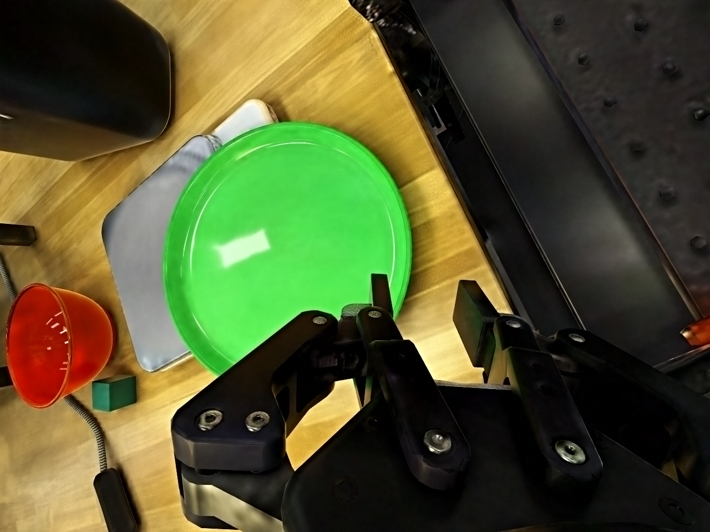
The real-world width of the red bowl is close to 4.1 inches.
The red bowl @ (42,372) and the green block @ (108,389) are 3.9 inches apart.
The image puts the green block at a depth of 12.9 inches.
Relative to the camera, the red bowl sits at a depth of 14.4 inches.
